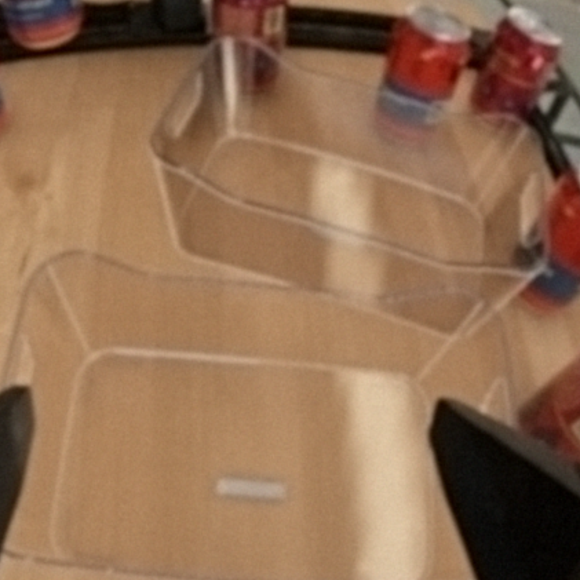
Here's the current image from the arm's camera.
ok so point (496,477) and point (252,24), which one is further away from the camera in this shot Point (252,24).
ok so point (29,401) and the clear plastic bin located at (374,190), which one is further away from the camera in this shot The clear plastic bin located at (374,190).
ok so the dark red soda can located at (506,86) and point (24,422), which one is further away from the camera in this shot The dark red soda can located at (506,86).
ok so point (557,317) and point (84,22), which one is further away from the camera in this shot Point (84,22).
